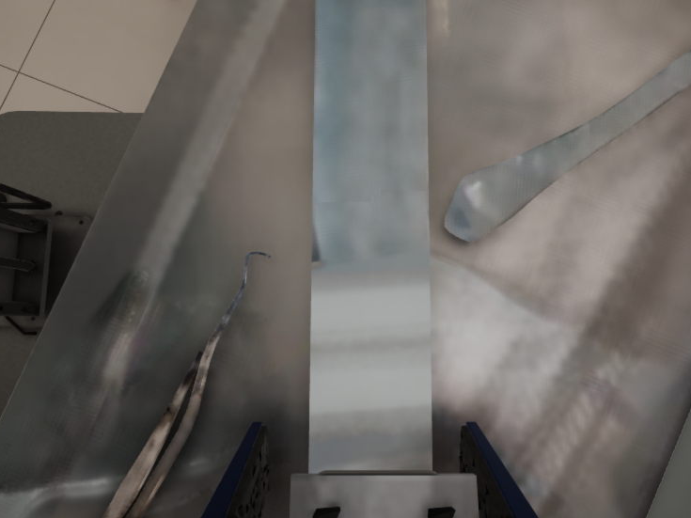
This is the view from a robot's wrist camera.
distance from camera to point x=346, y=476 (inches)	2.7
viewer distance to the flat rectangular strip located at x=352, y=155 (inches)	8.1
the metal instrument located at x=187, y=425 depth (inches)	7.5
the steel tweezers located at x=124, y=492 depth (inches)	7.4
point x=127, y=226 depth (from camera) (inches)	8.0
